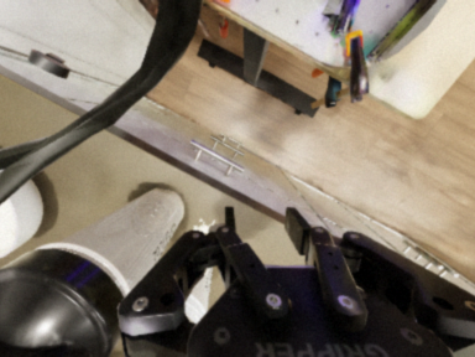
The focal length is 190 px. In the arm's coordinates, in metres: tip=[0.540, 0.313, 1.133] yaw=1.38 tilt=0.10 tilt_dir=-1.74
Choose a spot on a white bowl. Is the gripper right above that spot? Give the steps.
White bowl: at (30, 213)
Where the gripper would land: (246, 139)
Offset right in the image ≈ -0.327 m
Offset up in the image ≈ -0.050 m
Image right, in the arm's axes = (cos(yaw), sin(yaw)) = (cos(1.38), sin(1.38)) = (0.190, 0.982)
Image up, in the arm's axes = (-sin(yaw), cos(yaw)) = (-0.982, 0.190)
Move = offset right × image right + offset up × image up = -0.327 × (0.190, 0.982) + (-0.050) × (-0.982, 0.190) = (-0.013, -0.331) m
Goal = tip + move = (0.540, 0.313) + (-0.013, -0.331) = (0.527, -0.018) m
Length of the move = √((-0.013)² + (-0.331)²) = 0.331 m
Lined up (within 0.02 m)? 0.331 ≥ 0.02, so no
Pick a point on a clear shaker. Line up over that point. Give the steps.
Clear shaker: at (134, 223)
Where the gripper would land: (246, 139)
Offset right in the image ≈ -0.122 m
Offset up in the image ≈ -0.018 m
Image right, in the arm's axes = (cos(yaw), sin(yaw)) = (cos(1.38), sin(1.38)) = (0.190, 0.982)
Image up, in the arm's axes = (-sin(yaw), cos(yaw)) = (-0.982, 0.190)
Move = offset right × image right + offset up × image up = -0.122 × (0.190, 0.982) + (-0.018) × (-0.982, 0.190) = (-0.006, -0.123) m
Goal = tip + move = (0.540, 0.313) + (-0.006, -0.123) = (0.534, 0.190) m
Length of the move = √((-0.006)² + (-0.123)²) = 0.123 m
Lined up before the move (within 0.02 m)? 0.123 ≥ 0.02, so no
